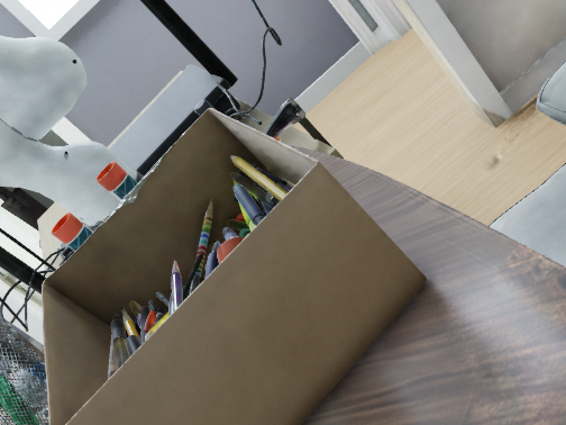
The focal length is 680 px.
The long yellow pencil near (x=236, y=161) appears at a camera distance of 541mm.
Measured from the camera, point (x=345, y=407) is 382mm away.
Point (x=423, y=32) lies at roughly 2001mm from the camera.
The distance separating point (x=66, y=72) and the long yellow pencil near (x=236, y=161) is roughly 503mm.
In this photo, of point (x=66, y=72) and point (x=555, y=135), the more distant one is point (x=555, y=135).
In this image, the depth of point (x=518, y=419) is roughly 301mm.
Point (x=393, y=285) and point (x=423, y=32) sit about 1744mm from each other.
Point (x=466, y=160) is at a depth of 2143mm.
